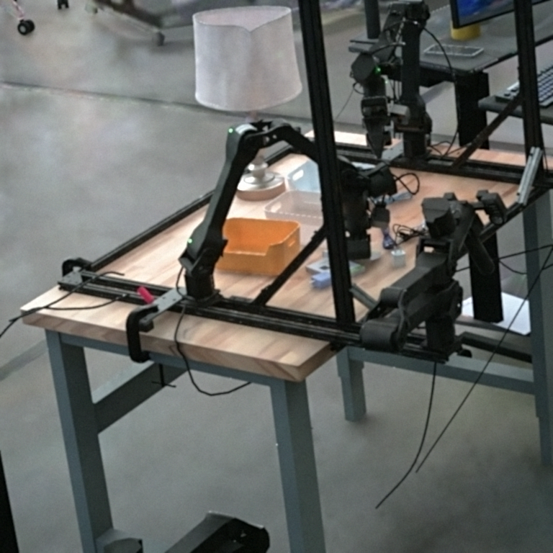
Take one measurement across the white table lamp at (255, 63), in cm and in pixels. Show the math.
Actual size: about 24.4 cm
Edges: (196, 67), (296, 61)
Apparent size = sqrt((296 - 196)^2 + (67 - 61)^2) = 100 px
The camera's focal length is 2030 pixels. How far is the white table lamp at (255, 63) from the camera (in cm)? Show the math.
Distance = focal length * actual size / apparent size = 2030 * 24.4 / 100 = 495.3 cm
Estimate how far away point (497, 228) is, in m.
4.74
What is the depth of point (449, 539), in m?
5.07
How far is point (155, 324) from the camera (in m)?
4.42
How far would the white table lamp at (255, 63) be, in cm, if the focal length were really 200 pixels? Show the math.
Distance = focal length * actual size / apparent size = 200 * 24.4 / 100 = 48.8 cm
